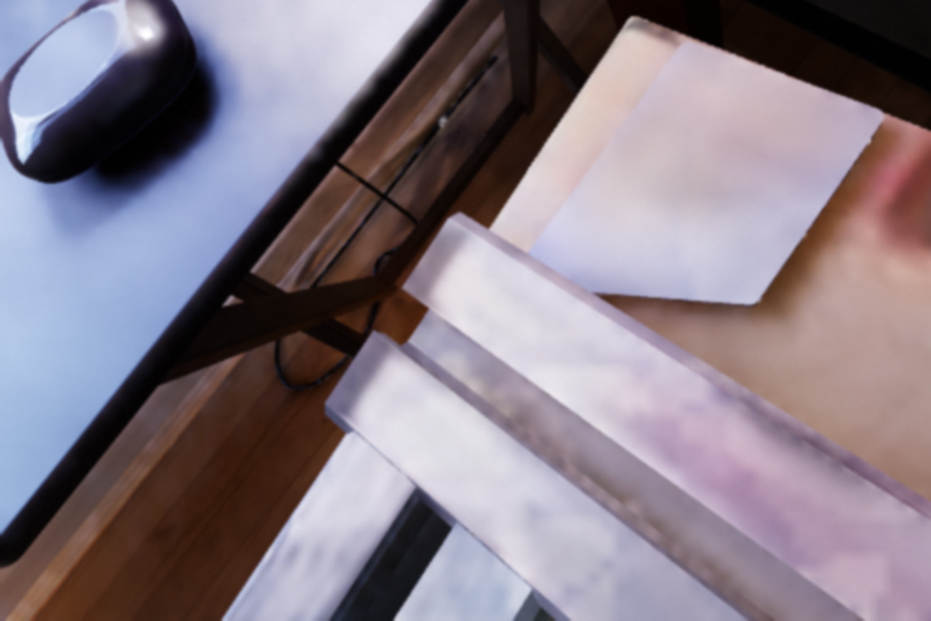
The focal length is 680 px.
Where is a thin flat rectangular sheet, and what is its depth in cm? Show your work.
Position in the image: (714, 228)
Edge pixels: (629, 297), (785, 74)
Size in pixels = √((785 - 629)² + (297 - 74)²) = 272 px
Physical size ≈ 5.8 cm
Distance from the camera = focal length × physical size / size in pixels = 680 × 5.8 / 272 = 14.5 cm
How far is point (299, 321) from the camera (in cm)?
55.5
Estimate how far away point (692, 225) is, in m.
0.143
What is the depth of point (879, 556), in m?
0.080
